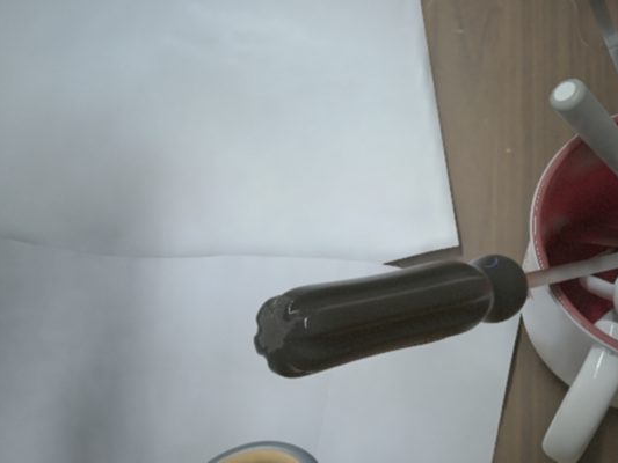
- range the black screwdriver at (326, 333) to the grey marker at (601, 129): 14.2 centimetres
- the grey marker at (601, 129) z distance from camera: 29.1 centimetres
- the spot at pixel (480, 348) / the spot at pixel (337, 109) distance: 13.7 centimetres
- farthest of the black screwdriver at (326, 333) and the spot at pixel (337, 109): The spot at pixel (337, 109)
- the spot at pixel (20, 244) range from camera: 41.9 centimetres
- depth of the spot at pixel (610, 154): 29.9 centimetres
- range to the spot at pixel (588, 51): 42.3 centimetres
